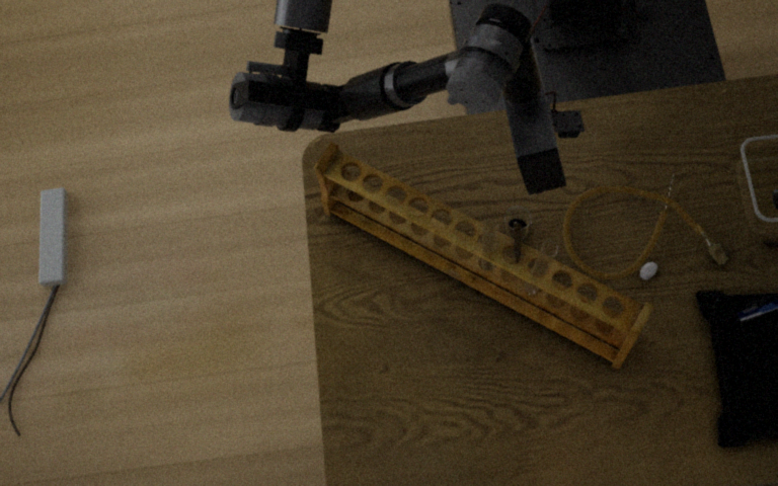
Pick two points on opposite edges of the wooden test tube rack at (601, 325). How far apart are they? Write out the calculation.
Real size ≈ 49.0 cm
Edges: (317, 176), (636, 338)
Size in pixels = √((636 - 317)² + (338 - 176)²) = 358 px
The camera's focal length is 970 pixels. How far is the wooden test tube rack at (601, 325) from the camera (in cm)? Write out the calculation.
Depth = focal length × real size / size in pixels = 970 × 49.0 / 358 = 132.8 cm
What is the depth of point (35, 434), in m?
2.17
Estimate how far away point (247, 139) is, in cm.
237.7
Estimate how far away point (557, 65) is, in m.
1.94
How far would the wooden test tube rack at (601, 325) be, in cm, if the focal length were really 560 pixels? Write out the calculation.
Depth = focal length × real size / size in pixels = 560 × 49.0 / 358 = 76.6 cm
